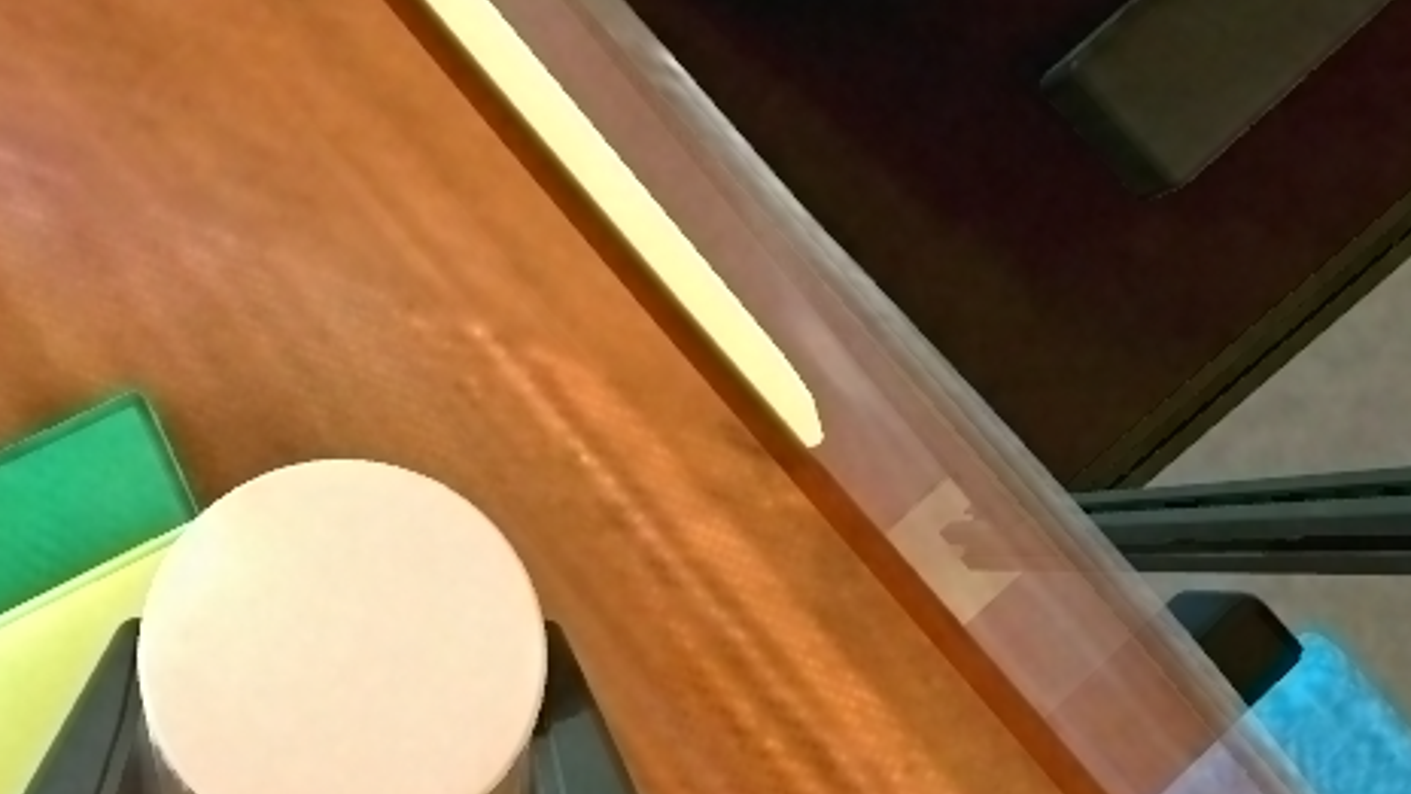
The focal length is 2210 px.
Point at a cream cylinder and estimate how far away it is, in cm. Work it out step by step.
Pixel: (314, 716)
Endpoints: (140, 642), (522, 757)
Span in the image = √((522 − 140)² + (757 − 642)²) = 399 px
Actual span ≈ 2.8 cm
Distance = focal length × actual span ÷ span in the image = 2210 × 2.8 ÷ 399 = 15.5 cm
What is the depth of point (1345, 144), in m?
0.823
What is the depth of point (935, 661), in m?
0.264
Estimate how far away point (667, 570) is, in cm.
26.3
